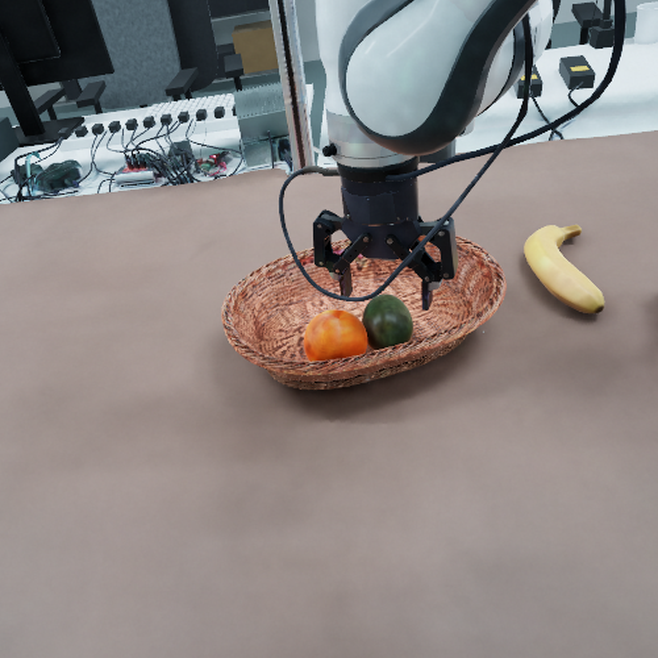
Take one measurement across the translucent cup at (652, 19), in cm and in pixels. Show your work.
Real span ≈ 10.5 cm
Endpoints: (650, 43), (654, 2)
Span in the image = √((654 − 650)² + (43 − 2)²) = 41 px
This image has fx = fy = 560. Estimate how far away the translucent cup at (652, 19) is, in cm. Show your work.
Depth = focal length × real span ÷ span in the image = 560 × 10.5 ÷ 41 = 143.4 cm
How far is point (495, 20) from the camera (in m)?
0.30
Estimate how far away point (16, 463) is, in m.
0.64
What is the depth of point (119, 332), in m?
0.81
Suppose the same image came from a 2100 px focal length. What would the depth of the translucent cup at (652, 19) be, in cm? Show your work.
Depth = focal length × real span ÷ span in the image = 2100 × 10.5 ÷ 41 = 537.8 cm
